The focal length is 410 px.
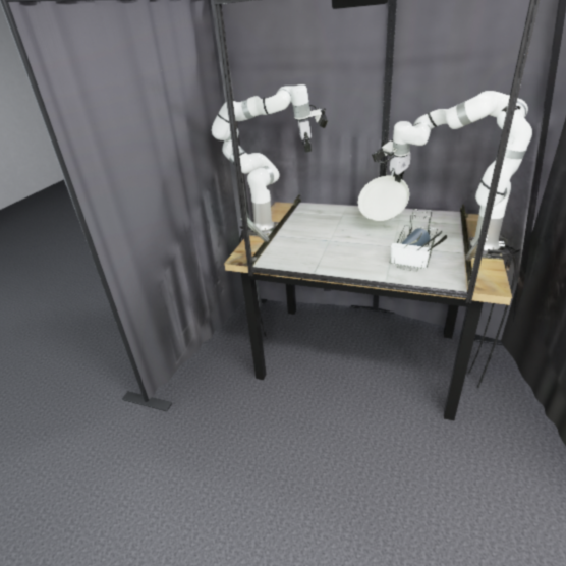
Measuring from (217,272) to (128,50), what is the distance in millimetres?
1343

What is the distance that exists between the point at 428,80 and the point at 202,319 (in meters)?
1.832

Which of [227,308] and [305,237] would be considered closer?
[305,237]

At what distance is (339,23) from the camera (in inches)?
77.29

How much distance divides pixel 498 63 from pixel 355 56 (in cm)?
65.0

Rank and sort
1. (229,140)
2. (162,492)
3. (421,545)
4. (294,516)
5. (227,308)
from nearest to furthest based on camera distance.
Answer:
(421,545) → (294,516) → (162,492) → (229,140) → (227,308)

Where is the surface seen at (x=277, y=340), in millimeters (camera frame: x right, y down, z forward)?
(-39, 373, 2651)

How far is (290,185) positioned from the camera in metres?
2.481

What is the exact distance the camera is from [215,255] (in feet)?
8.413

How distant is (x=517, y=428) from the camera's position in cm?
202.7

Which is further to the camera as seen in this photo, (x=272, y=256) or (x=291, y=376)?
(x=291, y=376)

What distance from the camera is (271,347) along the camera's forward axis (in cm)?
259.9

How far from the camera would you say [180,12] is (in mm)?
1876

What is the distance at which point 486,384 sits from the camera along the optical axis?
7.413 ft

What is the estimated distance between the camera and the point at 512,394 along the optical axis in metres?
2.194

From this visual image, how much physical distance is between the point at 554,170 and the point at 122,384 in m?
2.529

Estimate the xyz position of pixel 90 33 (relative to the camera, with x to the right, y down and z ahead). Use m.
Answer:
(-0.744, -0.963, 1.511)

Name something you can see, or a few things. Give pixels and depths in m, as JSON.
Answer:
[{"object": "white cutlery holder", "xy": [420, 256], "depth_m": 1.734}, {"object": "white plate", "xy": [390, 202], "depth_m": 2.024}]
